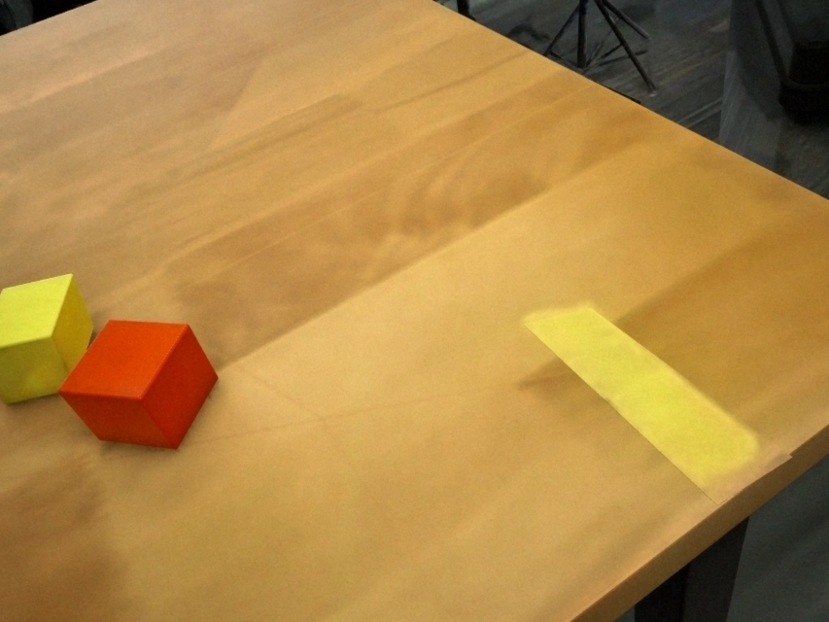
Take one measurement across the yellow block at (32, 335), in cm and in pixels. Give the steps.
Real size ≈ 4.3 cm
Edges: (21, 284), (46, 395)
Apparent size = √((46 − 21)² + (395 − 284)²) = 114 px
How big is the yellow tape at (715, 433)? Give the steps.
Real size ≈ 8.9 cm
Edges: (539, 319), (755, 481)
Apparent size = √((755 − 539)² + (481 − 319)²) = 270 px
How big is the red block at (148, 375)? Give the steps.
Real size ≈ 5.1 cm
Edges: (102, 441), (187, 323)
Apparent size = √((187 − 102)² + (441 − 323)²) = 145 px
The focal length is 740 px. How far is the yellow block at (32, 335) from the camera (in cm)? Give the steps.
Depth = focal length × real size ÷ apparent size = 740 × 4.3 ÷ 114 = 27.9 cm
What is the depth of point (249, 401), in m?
0.26
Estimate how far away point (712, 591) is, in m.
0.40
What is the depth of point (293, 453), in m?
0.24
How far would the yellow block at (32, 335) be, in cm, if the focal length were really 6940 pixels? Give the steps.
Depth = focal length × real size ÷ apparent size = 6940 × 4.3 ÷ 114 = 261.8 cm
